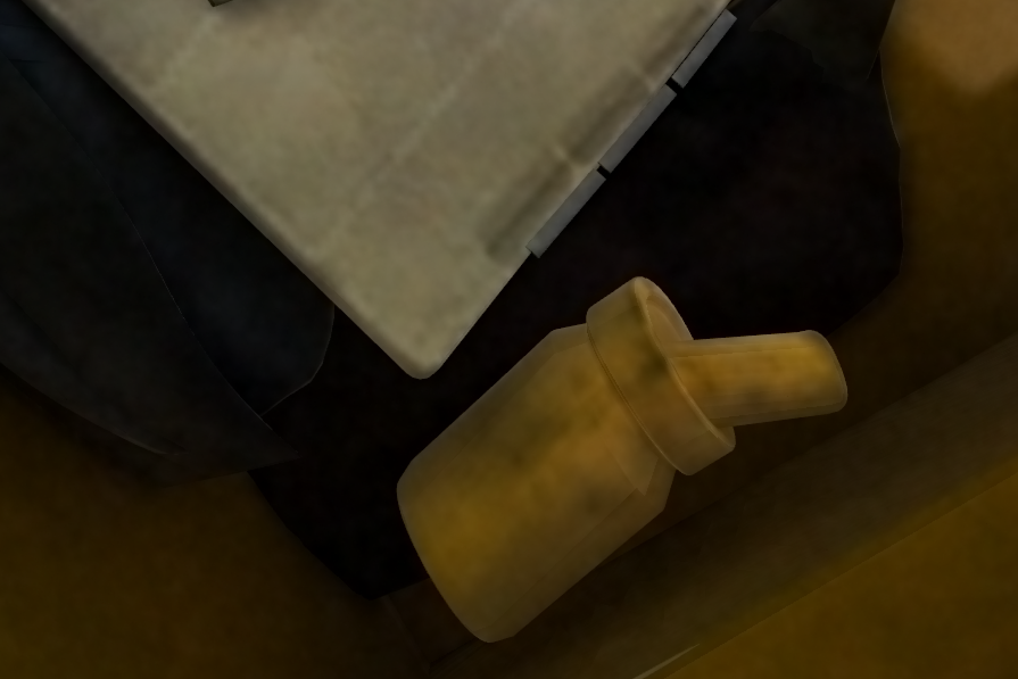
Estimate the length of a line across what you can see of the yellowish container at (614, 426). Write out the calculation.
Physical size: about 14.6 cm
Edges: (421, 560), (746, 335)
Size in pixels = sqrt((746 - 421)^2 + (560 - 335)^2) = 395 px
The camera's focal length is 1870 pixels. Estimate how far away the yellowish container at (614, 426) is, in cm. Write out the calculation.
Distance from the camera = focal length * physical size / size in pixels = 1870 * 14.6 / 395 = 69.1 cm
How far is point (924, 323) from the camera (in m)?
0.836
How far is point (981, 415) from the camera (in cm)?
69.8
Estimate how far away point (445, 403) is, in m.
0.761
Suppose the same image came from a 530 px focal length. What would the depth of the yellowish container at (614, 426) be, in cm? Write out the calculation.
Distance from the camera = focal length * physical size / size in pixels = 530 * 14.6 / 395 = 19.6 cm
